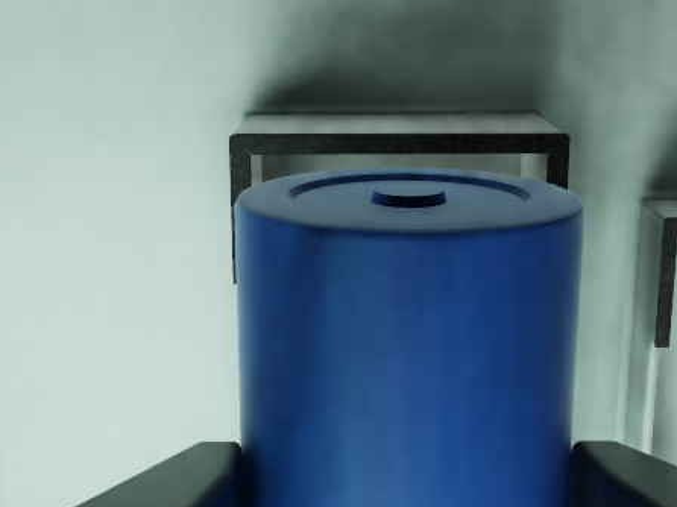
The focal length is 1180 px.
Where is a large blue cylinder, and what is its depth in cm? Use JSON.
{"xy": [465, 480], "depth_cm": 10.1}
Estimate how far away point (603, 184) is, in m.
0.156
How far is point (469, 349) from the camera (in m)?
0.098
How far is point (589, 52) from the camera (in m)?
0.151
